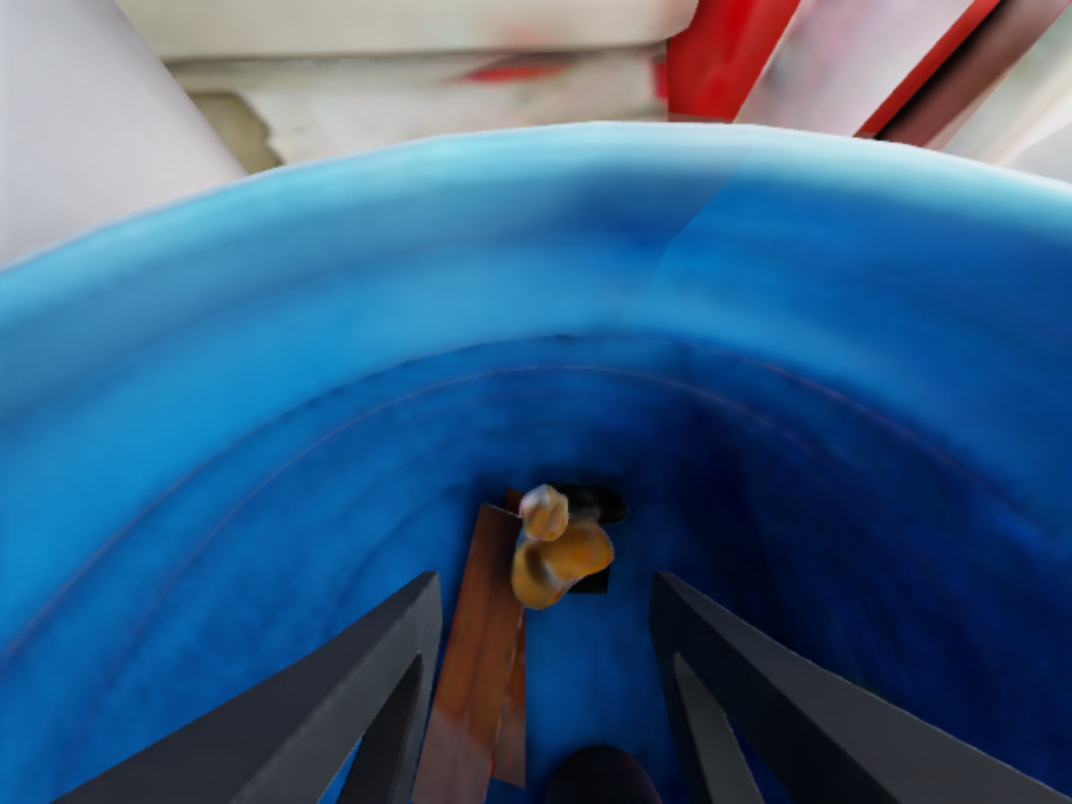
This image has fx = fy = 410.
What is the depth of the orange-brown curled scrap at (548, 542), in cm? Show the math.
Actual size: about 2.8 cm
Edge pixels: (512, 568), (586, 516)
Size in pixels = sqrt((586 - 512)^2 + (568 - 516)^2) = 90 px
Distance from the camera = focal length * actual size / size in pixels = 410 * 2.8 / 90 = 12.8 cm
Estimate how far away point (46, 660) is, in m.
0.066
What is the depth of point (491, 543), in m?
0.140
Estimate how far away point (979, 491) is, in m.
0.069
